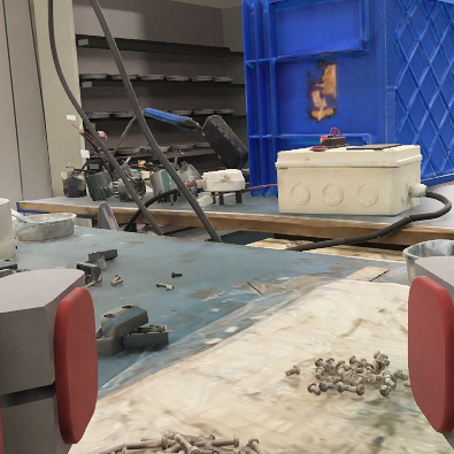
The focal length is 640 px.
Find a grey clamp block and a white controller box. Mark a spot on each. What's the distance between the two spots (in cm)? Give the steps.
Grey clamp block: pixel (124, 316), depth ≈ 33.1 cm
White controller box: pixel (328, 164), depth ≈ 77.8 cm
Gap across the image ≈ 21.8 cm
Depth gap = 77.8 - 33.1 = 44.7 cm
Total distance = √(gap across the image² + depth gap²) = √(21.8² + 44.7²) = 49.7 cm
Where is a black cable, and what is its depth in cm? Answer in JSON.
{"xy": [386, 231], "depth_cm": 69.9}
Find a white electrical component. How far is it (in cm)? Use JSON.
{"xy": [213, 179], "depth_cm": 91.8}
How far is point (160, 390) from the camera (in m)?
0.274
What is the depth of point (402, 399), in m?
0.255
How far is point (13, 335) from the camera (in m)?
0.120
